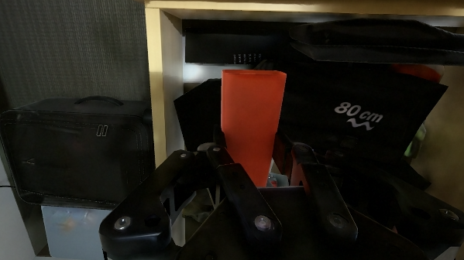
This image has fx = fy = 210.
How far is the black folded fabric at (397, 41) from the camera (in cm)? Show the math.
Physical span ~ 3.5 cm
Endpoints: (396, 63), (399, 19)
Apparent span = sqrt((399 - 396)**2 + (63 - 19)**2) = 44 px
Distance from the camera = focal length * physical span / apparent span = 210 * 3.5 / 44 = 16.7 cm
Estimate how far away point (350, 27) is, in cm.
17.0
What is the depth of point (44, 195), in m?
0.75
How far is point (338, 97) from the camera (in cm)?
20.2
